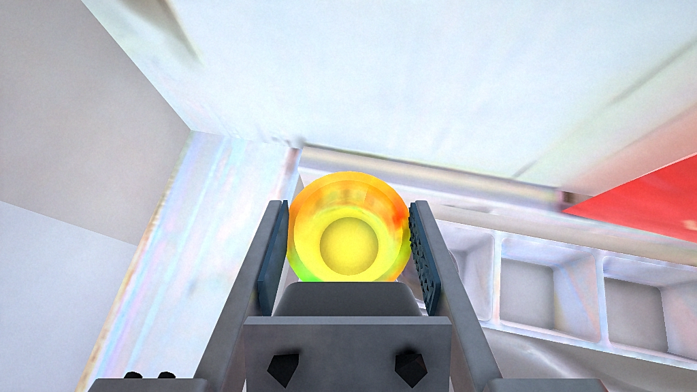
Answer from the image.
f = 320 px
the red packet bag @ (672, 202) left-right relation to gripper - Right
